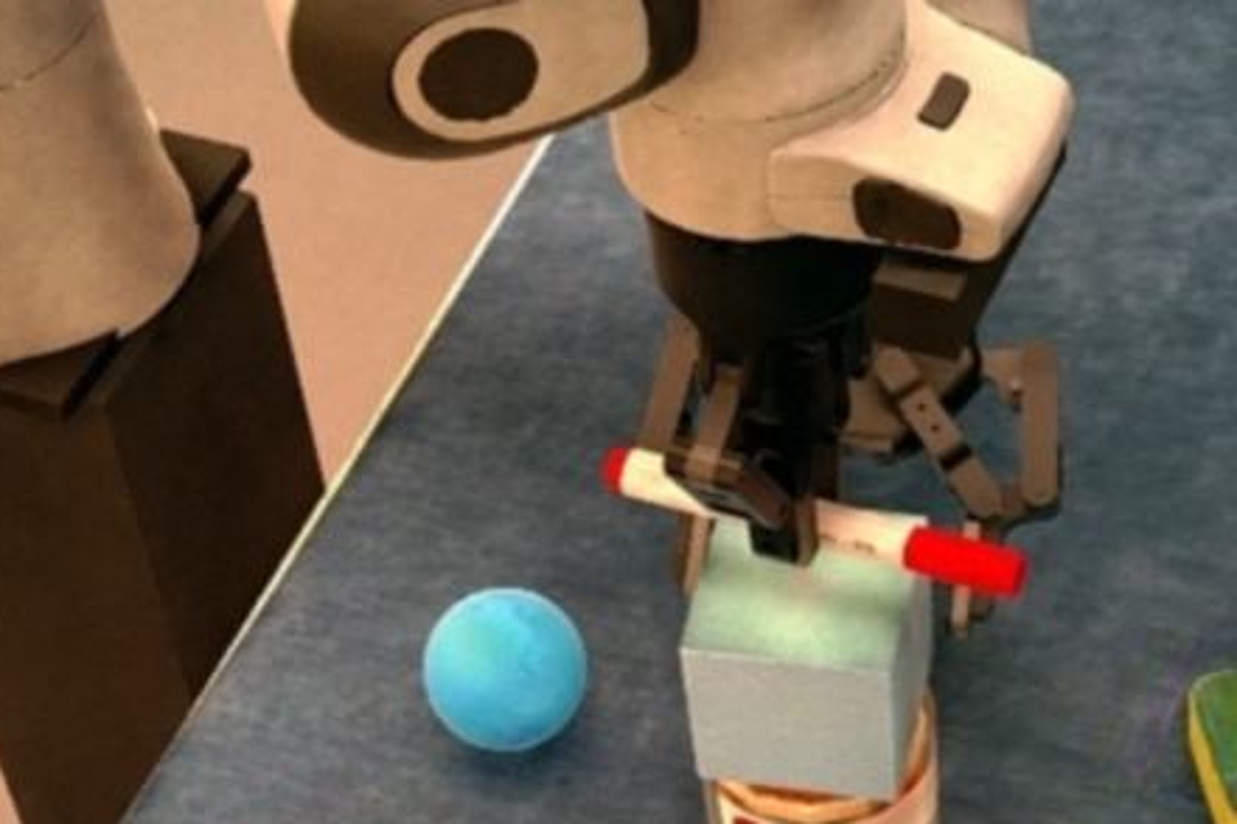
Find the depth of the blue ball.
About 1265 mm.
Find the depth of the white marker near (884, 547).
About 1122 mm.
Wider than 27 mm? I mean the blue ball. True or false?
True.
